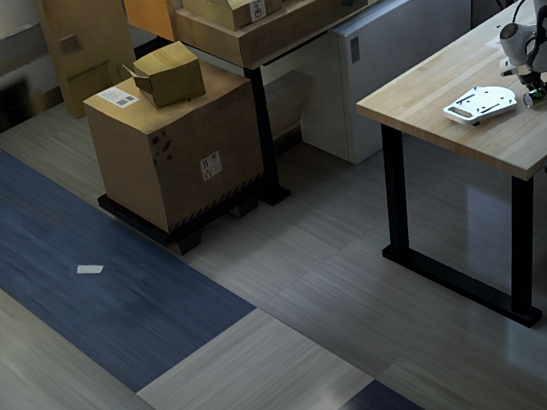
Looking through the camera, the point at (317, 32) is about 449 cm away.
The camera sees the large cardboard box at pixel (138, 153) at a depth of 427 cm.
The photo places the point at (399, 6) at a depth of 471 cm.
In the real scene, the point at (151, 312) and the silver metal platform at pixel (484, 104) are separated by 153 cm, point to point.
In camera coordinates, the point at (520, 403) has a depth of 360 cm.
